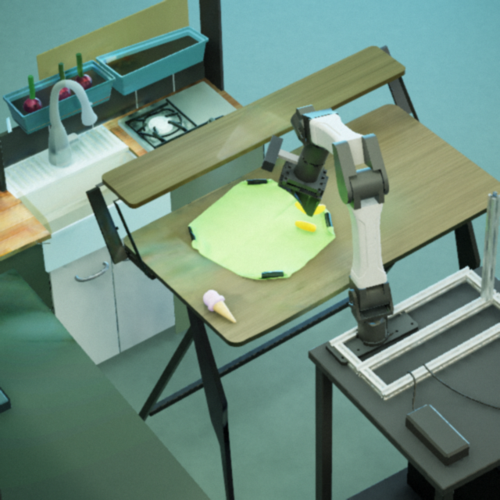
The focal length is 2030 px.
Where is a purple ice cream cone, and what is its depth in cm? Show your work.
Position in the image: (214, 300)
Edge pixels: (205, 293), (235, 322)
Size in pixels = √((235 − 205)² + (322 − 293)²) = 42 px
Actual size ≈ 9.0 cm
Depth = focal length × actual size / size in pixels = 2030 × 9.0 / 42 = 435.0 cm
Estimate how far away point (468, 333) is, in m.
4.33
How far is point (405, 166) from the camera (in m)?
4.68
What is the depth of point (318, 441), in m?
4.47
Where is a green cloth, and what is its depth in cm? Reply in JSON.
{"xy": [243, 237], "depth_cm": 450.8}
